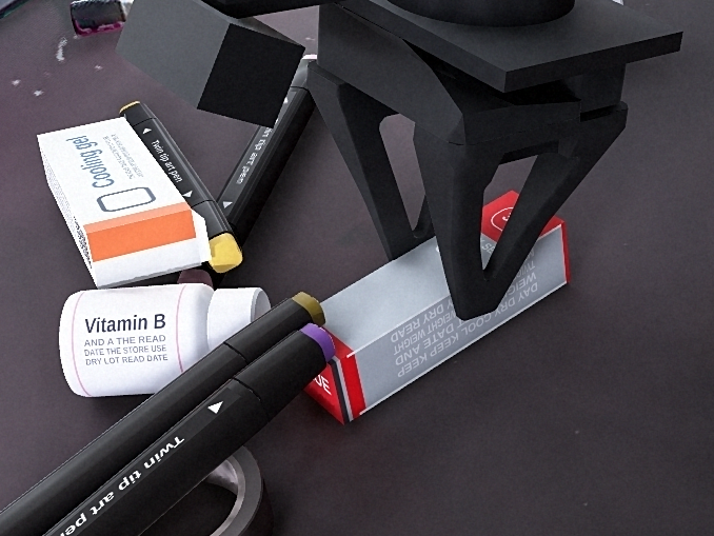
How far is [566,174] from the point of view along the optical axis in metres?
0.420

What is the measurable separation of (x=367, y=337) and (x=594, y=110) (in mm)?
96

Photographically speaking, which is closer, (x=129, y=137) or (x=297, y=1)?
(x=297, y=1)

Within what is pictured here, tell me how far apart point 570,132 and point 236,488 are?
0.464 ft

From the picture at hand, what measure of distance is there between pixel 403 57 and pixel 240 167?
146mm

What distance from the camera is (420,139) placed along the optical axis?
39.0 centimetres

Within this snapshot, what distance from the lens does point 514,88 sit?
35.8cm

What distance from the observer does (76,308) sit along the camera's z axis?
1.462 feet

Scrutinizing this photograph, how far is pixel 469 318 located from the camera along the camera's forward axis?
0.442 m

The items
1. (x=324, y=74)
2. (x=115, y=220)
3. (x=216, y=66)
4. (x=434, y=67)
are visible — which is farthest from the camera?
(x=115, y=220)

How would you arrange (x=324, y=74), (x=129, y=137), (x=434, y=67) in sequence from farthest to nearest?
(x=129, y=137), (x=324, y=74), (x=434, y=67)

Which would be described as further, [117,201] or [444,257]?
[117,201]

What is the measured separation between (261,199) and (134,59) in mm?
165

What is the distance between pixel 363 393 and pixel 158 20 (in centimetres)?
13.7

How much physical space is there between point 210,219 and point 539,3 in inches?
5.64

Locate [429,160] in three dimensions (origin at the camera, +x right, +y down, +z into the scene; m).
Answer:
(0.020, -0.030, 0.393)

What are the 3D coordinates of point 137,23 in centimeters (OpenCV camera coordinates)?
(-5.6, -6.2, 36.2)

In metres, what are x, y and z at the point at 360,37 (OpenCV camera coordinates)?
(0.001, -0.066, 0.405)

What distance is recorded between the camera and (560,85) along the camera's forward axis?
40.5 centimetres

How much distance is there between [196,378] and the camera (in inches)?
16.11

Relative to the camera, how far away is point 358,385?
43.0 cm

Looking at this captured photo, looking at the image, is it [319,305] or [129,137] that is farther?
[129,137]

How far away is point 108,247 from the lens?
0.453 m
